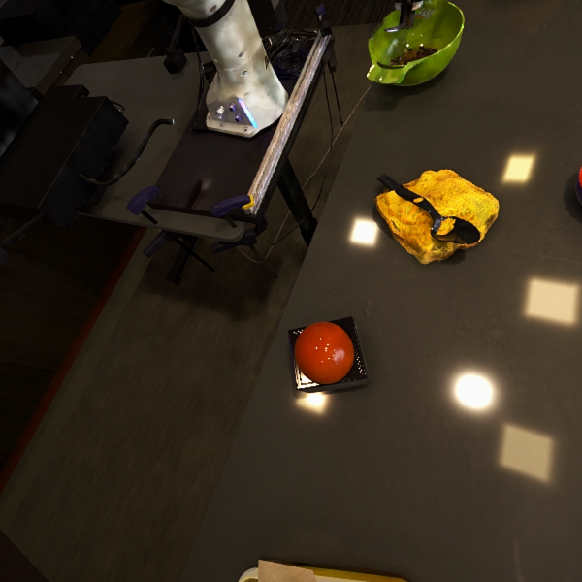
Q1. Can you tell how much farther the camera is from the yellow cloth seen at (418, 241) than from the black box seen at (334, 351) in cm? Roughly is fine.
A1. 10 cm

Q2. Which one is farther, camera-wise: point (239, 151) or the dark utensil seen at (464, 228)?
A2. point (239, 151)

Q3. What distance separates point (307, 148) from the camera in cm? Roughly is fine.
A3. 199 cm

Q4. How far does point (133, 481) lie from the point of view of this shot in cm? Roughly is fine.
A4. 156 cm

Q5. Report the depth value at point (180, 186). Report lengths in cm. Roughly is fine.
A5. 80 cm

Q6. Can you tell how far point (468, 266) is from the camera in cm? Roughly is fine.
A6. 55 cm

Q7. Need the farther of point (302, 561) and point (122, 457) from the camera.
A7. point (122, 457)

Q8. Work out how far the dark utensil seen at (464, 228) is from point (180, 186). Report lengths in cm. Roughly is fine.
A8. 64 cm

